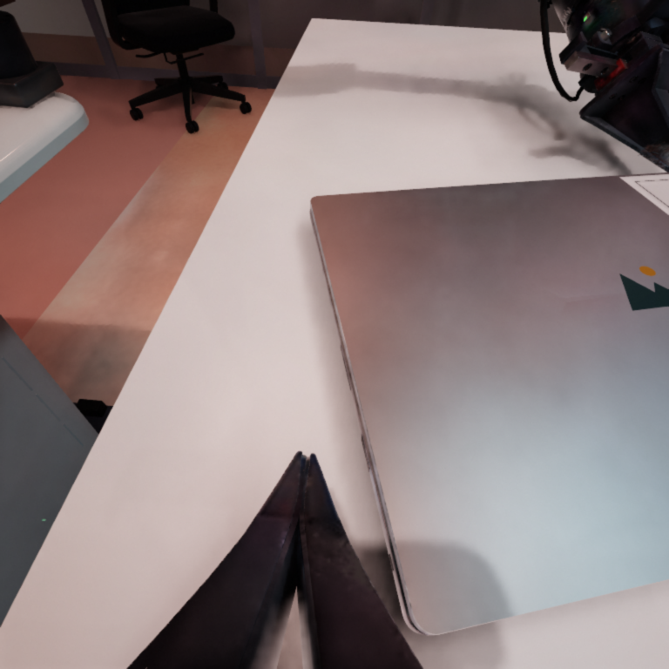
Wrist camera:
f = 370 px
Depth to pixel 34,242, please. About 140.1 centimetres.
What's the camera's distance to pixel 287,348? About 19.0 centimetres.
Which is the more faraway one, pixel 448,463 or pixel 556,246? Pixel 556,246.
